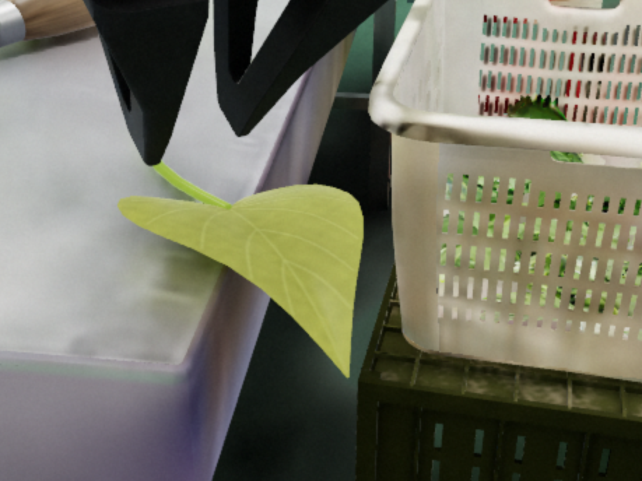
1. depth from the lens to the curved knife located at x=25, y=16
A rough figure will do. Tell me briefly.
35 centimeters or so.
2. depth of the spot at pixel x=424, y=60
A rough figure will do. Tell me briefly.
116 centimeters or so.
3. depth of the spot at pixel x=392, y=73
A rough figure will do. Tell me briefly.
97 centimeters or so.
